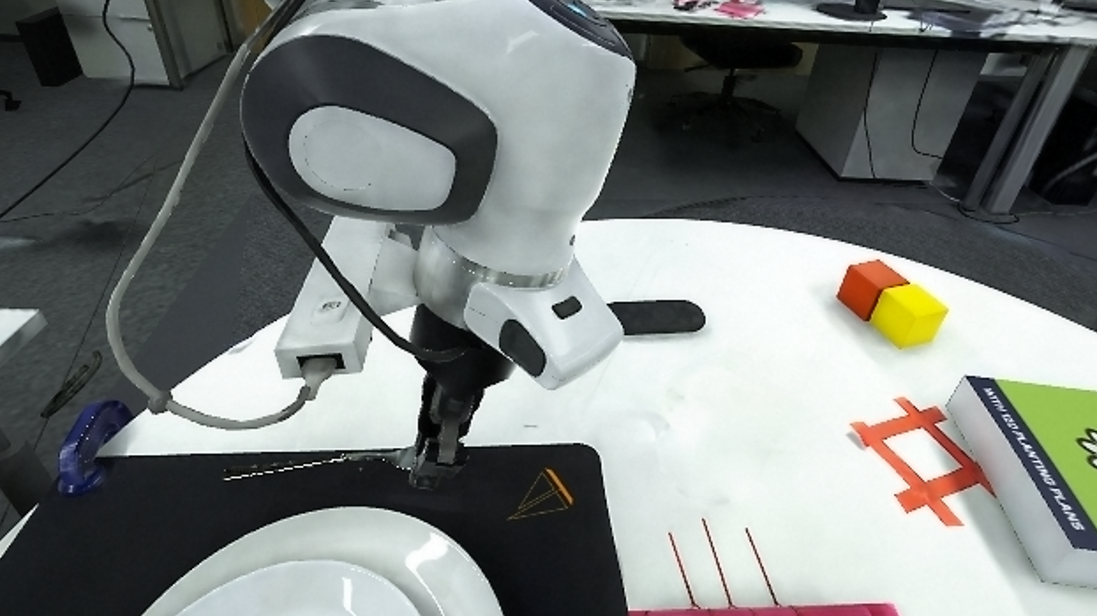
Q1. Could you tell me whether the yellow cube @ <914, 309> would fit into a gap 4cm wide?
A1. no

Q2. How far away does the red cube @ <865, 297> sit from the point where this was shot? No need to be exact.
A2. 71cm

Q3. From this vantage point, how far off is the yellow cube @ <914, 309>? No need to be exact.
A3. 66cm

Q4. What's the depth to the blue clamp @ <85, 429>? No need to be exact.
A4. 48cm

